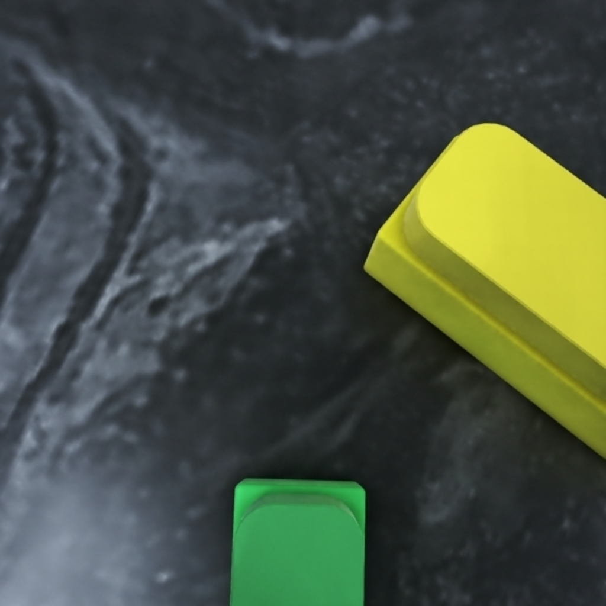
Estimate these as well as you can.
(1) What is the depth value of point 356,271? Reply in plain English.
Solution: The photo places point 356,271 at a depth of 201 mm.
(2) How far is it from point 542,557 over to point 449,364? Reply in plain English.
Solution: As the crow flies, point 542,557 to point 449,364 is 55 mm.
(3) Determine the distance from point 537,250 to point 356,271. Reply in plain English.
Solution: Between point 537,250 and point 356,271, the distance is 66 mm.
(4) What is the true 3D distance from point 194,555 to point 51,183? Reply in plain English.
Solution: The real-world distance between point 194,555 and point 51,183 is approximately 110 mm.
